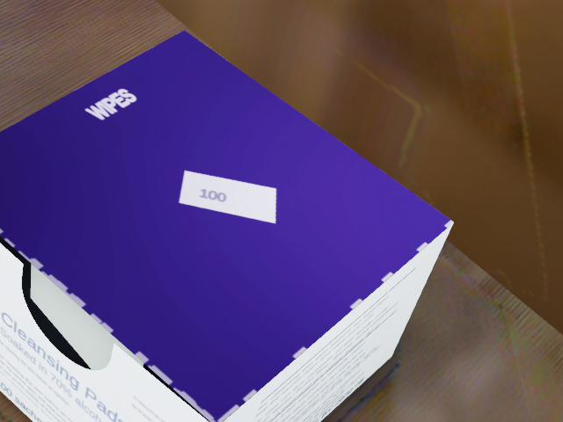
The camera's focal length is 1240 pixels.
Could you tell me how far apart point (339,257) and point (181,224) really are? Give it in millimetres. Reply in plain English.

Somewhere around 41 mm.

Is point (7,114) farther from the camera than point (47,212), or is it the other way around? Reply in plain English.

Point (7,114) is the more distant one.

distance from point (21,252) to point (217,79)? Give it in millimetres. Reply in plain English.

Just about 83 mm.

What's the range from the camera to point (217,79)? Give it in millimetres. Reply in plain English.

351 mm, roughly.

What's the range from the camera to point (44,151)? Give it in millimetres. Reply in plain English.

Point (44,151) sits about 320 mm away.

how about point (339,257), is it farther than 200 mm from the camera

yes

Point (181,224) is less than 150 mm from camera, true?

no

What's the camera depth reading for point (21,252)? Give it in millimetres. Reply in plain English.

That's 299 mm.

